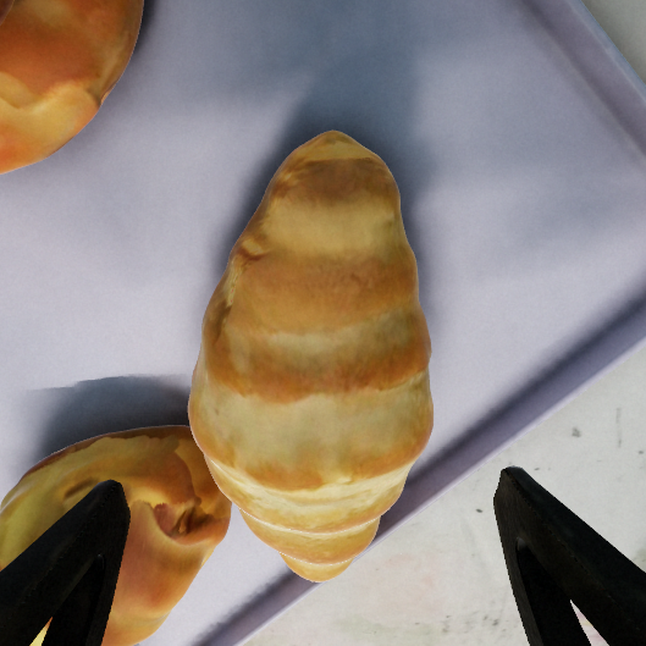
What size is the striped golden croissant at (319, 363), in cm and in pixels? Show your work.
Real size ≈ 8.8 cm
Edge pixels: (240, 512), (401, 213)
Size in the image = √((401 - 240)² + (512 - 213)²) = 340 px
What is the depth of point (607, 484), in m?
0.162
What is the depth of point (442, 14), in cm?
10.4
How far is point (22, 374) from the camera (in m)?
0.143
